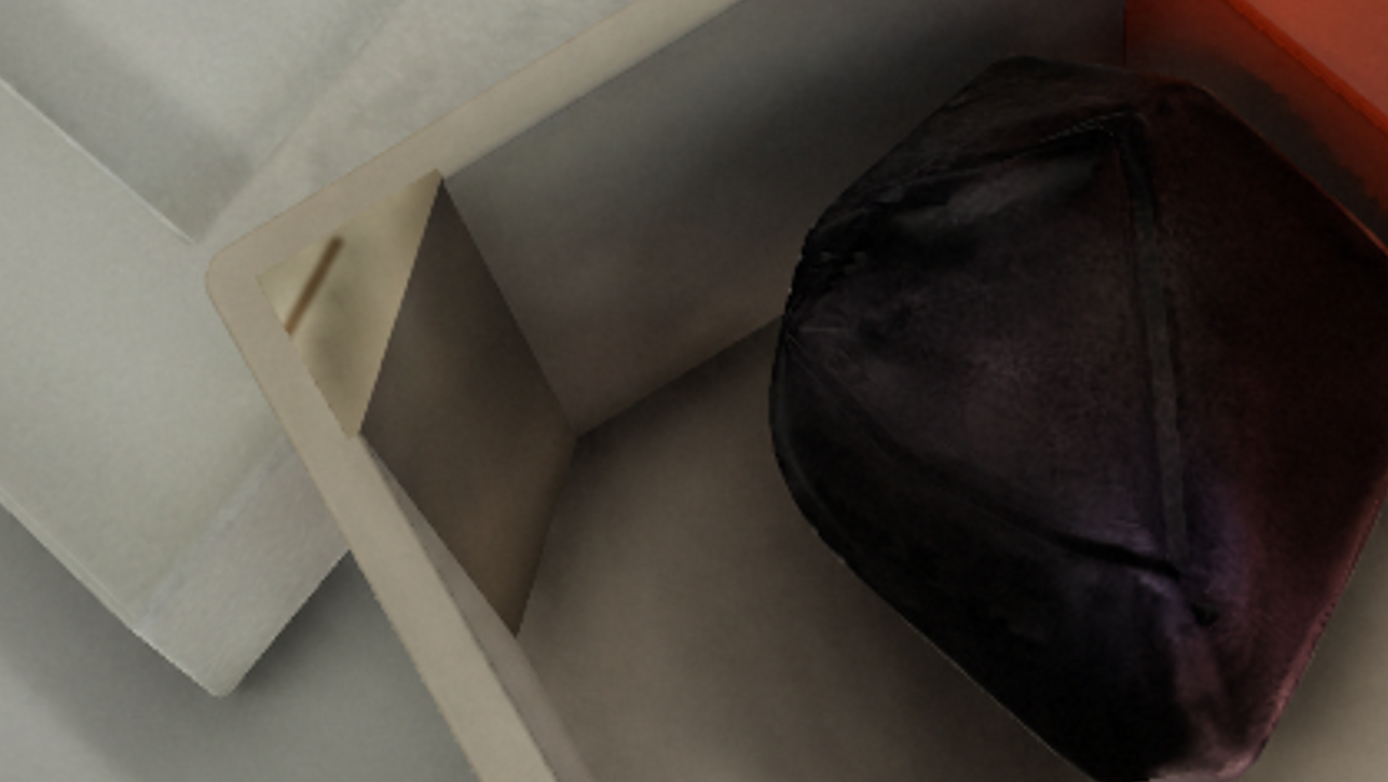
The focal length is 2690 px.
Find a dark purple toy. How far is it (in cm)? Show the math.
Pixel: (1187, 485)
Edge pixels: (858, 178), (1337, 602)
Apparent size = sqrt((1337 - 858)**2 + (602 - 178)**2) = 640 px
True size ~ 5.2 cm
Depth = focal length * true size / apparent size = 2690 * 5.2 / 640 = 21.9 cm
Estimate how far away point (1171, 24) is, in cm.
22.9
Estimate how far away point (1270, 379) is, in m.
0.212
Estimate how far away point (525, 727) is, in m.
0.185
